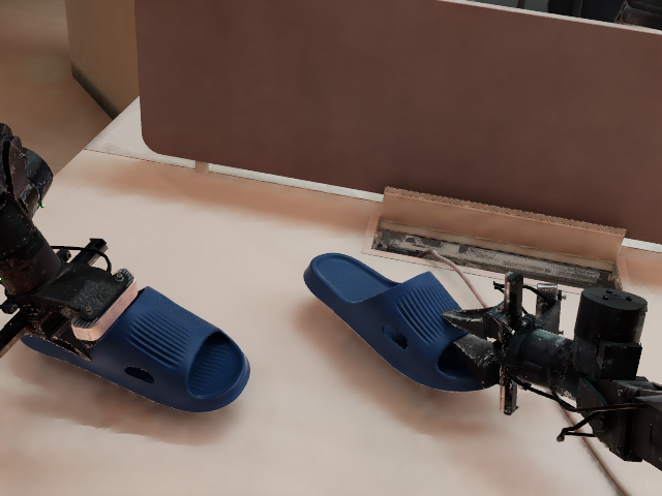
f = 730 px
Looking at this photo, would you say the beige cable box lid at pixel column 457, row 215 is nearer to the camera than the blue slipper at pixel column 385, row 322? (Y/N)
N.
how far away is the blue slipper at pixel column 385, row 322 from the surface at column 477, row 275
Close to 11.4 inches.
Pick the nearer of the grey cable at pixel column 597, row 452 and the surface at column 610, row 344.
Closer: the surface at column 610, row 344
What distance separates the surface at column 286, row 345 from the camera?
Its depth is about 35.9 inches.
which one is more distant the surface at column 418, row 305 or the surface at column 480, row 142
The surface at column 480, row 142, by depth.
Taking depth into account, what's the distance between the grey cable at pixel column 597, row 452 and the surface at column 610, row 344?
Close to 7.7 inches.
What's the length of the vector from the surface at column 286, row 345 to the beige cable box lid at pixel column 457, row 215?
I'd say 15.4 inches.
